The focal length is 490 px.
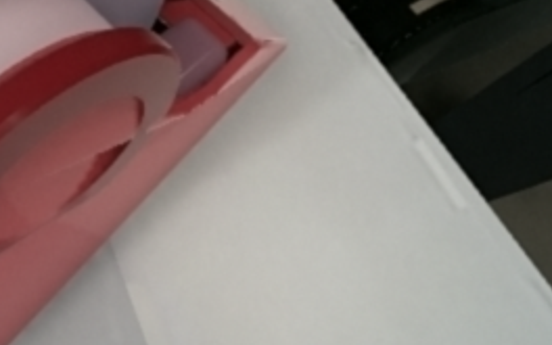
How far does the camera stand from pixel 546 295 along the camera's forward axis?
12.1 centimetres

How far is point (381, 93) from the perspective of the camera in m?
0.126

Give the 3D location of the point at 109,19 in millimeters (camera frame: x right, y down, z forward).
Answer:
(-26, -24, 73)

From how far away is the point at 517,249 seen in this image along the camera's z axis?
0.123m

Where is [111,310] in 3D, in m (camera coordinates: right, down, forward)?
(-0.033, 0.027, 0.098)

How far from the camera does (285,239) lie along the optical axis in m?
0.111

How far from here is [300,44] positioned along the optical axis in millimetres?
125

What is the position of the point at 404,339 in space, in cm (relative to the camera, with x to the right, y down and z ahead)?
(2.1, 3.0, 11.2)

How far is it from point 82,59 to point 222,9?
2.15 inches

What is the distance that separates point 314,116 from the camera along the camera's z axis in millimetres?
121

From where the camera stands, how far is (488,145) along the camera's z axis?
0.858 m

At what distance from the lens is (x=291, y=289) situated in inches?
4.29

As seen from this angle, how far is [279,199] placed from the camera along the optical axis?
4.46 inches
